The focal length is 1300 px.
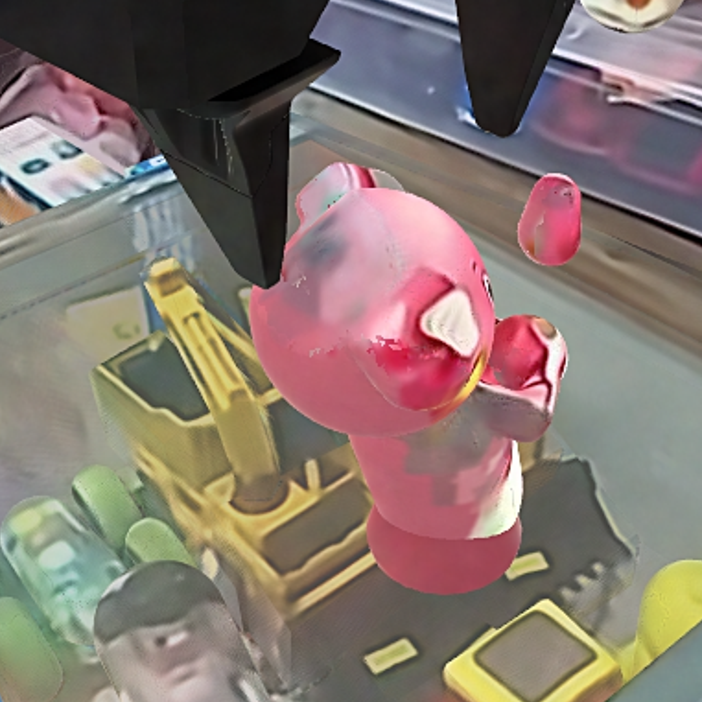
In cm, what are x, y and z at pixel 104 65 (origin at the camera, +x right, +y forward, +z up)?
(-3.9, 20.6, 4.5)

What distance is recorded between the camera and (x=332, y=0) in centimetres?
62.2

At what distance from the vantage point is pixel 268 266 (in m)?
0.282

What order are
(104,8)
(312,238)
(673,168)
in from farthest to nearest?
(673,168) → (312,238) → (104,8)

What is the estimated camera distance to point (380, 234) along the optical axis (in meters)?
0.348

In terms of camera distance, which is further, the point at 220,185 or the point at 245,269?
the point at 245,269

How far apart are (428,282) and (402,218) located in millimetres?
21

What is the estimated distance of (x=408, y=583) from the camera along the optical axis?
420 millimetres

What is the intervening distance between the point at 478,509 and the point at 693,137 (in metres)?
0.201

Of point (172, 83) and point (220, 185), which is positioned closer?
point (172, 83)

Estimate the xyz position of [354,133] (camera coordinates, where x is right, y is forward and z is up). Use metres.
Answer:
(0.002, 0.659, 0.111)

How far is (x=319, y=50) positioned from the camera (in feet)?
0.755

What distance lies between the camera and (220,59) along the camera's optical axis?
0.206 meters

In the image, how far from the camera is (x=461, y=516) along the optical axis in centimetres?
40.3

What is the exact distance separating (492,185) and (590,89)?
0.082 metres

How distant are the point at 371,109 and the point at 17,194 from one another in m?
0.658

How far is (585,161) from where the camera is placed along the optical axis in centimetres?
56.1
